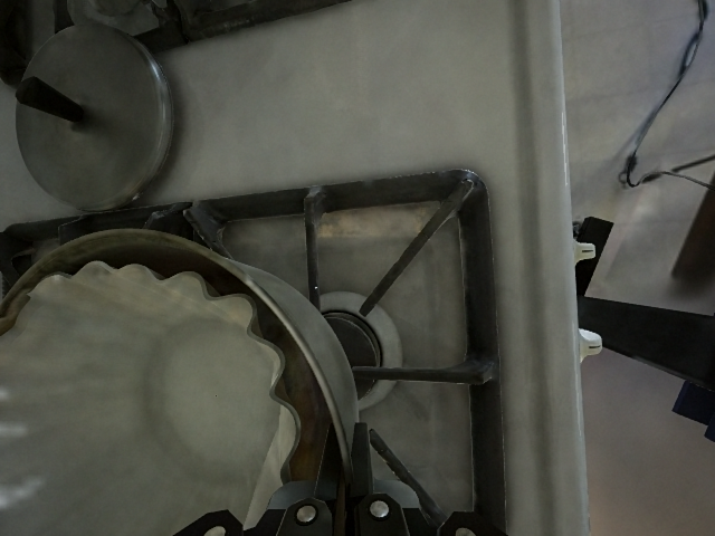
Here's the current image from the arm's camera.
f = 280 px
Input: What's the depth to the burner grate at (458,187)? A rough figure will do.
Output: 17 cm
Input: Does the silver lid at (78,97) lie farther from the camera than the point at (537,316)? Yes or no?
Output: yes
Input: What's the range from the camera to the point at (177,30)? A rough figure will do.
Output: 24 cm
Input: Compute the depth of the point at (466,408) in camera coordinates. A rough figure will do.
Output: 20 cm
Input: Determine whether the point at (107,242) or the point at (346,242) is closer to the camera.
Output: the point at (107,242)
